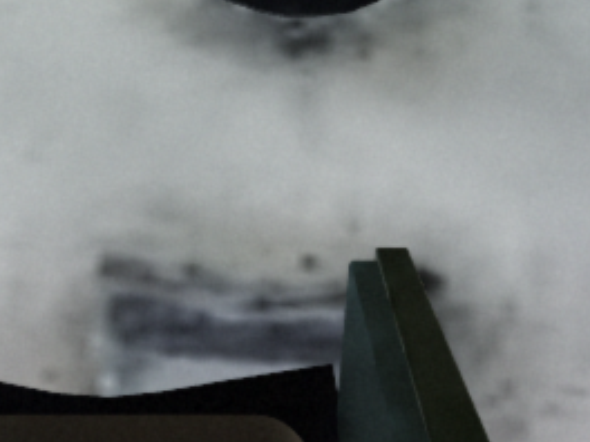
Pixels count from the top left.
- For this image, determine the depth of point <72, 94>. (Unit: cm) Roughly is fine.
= 24
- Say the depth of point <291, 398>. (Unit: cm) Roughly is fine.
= 17
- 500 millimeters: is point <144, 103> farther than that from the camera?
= nope
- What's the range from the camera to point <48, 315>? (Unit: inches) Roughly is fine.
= 9
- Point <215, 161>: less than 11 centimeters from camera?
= nope
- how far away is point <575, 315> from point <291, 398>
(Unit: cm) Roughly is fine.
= 8
